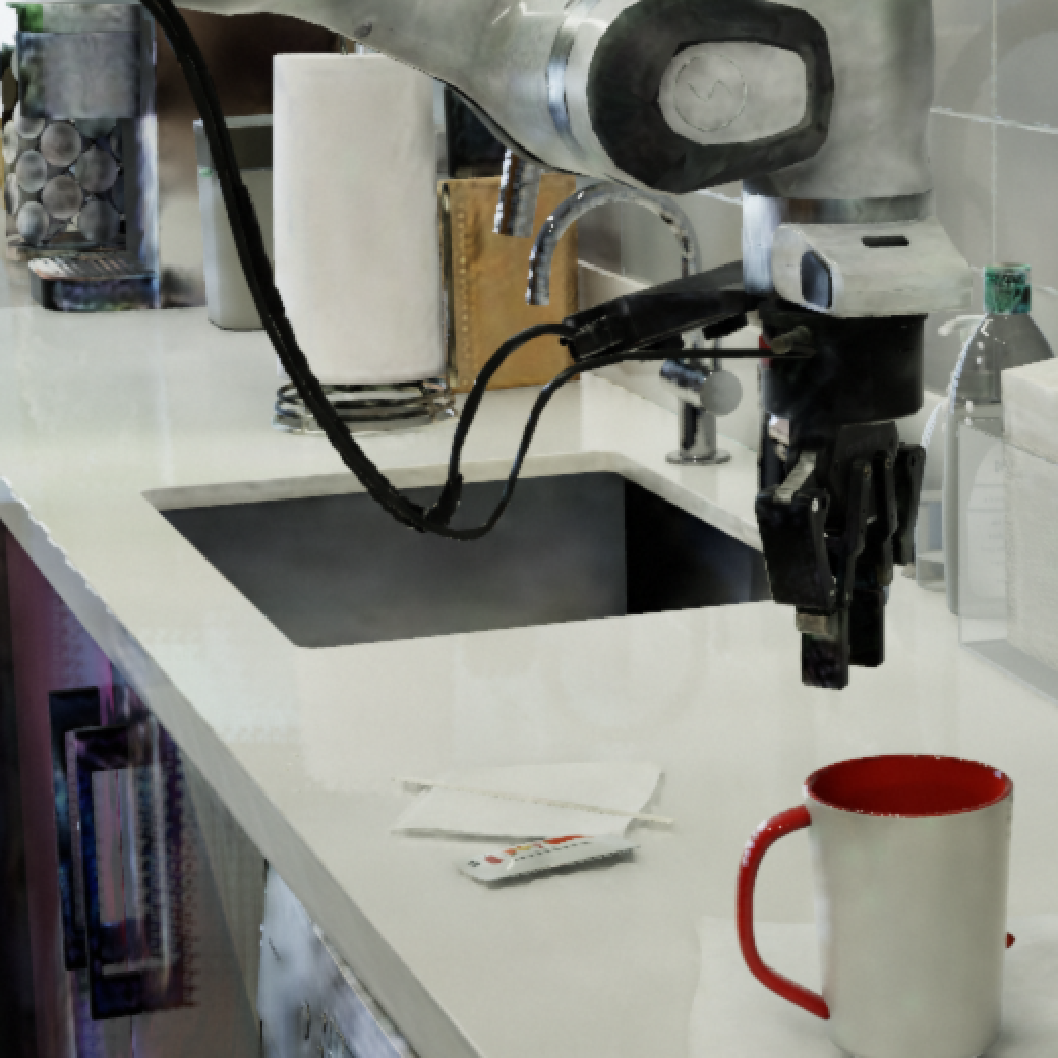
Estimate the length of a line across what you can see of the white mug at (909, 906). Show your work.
True size: about 11.3 cm
Endpoints: (735, 906), (1007, 906)
Apparent size = 1007 - 735 = 272 px
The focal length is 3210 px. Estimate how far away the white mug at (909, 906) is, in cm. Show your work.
Distance = focal length * true size / apparent size = 3210 * 11.3 / 272 = 133.4 cm
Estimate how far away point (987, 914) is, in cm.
132.9
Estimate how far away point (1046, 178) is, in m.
2.15
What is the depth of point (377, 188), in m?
2.75
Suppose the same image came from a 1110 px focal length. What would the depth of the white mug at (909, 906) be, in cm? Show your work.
Distance = focal length * true size / apparent size = 1110 * 11.3 / 272 = 46.1 cm
